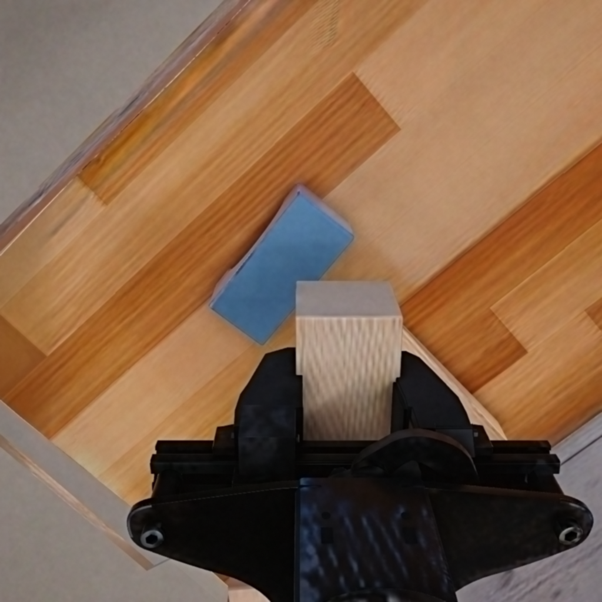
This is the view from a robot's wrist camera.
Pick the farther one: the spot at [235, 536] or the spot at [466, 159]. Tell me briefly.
The spot at [466, 159].
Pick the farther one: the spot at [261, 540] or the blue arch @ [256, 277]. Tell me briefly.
The blue arch @ [256, 277].
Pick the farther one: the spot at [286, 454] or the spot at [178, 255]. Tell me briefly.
The spot at [178, 255].
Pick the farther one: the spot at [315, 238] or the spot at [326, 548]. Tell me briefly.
The spot at [315, 238].
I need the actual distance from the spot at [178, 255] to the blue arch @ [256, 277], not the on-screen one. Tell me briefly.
Roughly 1.9 inches.
